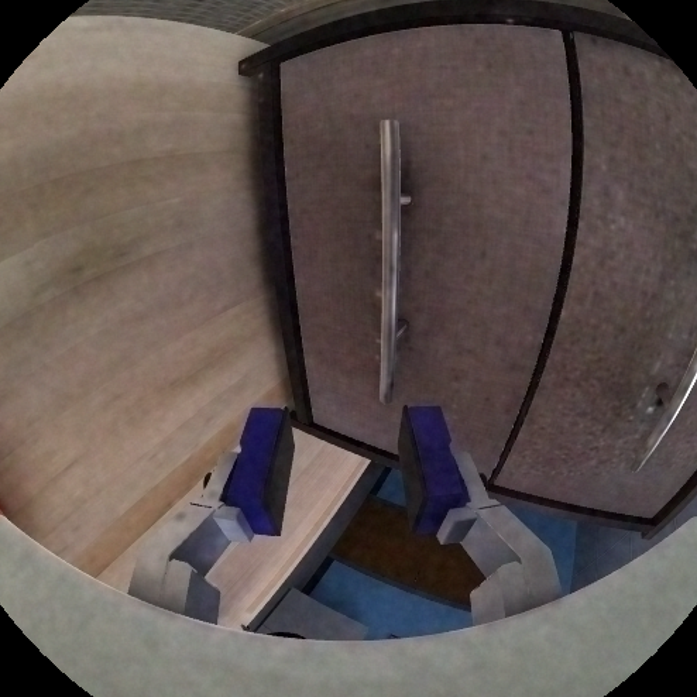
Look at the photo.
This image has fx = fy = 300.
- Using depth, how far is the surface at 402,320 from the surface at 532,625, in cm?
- In the real scene, the surface at 402,320 and the surface at 532,625 are separated by 19.8 cm, point to point.
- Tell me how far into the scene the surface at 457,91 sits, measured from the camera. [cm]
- The surface at 457,91 appears at a camera distance of 11.8 cm.
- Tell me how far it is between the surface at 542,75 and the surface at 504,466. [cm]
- As the crow flies, the surface at 542,75 to the surface at 504,466 is 29.1 cm.
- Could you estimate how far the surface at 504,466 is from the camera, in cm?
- Relative to the camera, the surface at 504,466 sits at a depth of 22.6 cm.
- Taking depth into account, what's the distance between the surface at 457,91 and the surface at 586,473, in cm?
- Measured point to point, the surface at 457,91 and the surface at 586,473 are 29.9 cm apart.
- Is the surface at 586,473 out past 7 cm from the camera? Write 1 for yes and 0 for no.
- 1
